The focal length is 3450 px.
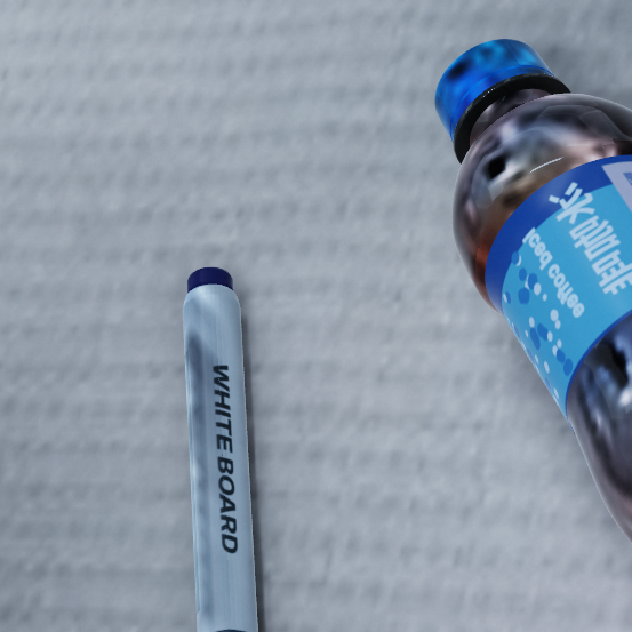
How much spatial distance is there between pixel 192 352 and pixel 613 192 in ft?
0.454

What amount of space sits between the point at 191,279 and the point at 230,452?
54 mm

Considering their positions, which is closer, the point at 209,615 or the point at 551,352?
the point at 551,352

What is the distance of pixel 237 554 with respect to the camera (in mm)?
830

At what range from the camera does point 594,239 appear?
2.508 feet

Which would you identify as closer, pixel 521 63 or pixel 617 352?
pixel 617 352

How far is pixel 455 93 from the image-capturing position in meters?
0.822

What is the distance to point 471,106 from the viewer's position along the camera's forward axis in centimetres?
81.5

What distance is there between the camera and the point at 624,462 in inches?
28.98

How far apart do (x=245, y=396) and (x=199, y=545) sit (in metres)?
0.047

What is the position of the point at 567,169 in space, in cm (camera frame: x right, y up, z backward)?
(5.7, 3.3, -77.8)

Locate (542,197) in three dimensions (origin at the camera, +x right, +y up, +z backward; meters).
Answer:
(0.051, 0.027, -0.777)

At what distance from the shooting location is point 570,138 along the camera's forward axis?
30.77 inches

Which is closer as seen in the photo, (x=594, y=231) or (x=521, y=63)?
(x=594, y=231)

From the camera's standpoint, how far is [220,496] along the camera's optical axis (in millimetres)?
838

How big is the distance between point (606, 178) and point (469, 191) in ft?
0.113

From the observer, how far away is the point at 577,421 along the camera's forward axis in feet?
2.484
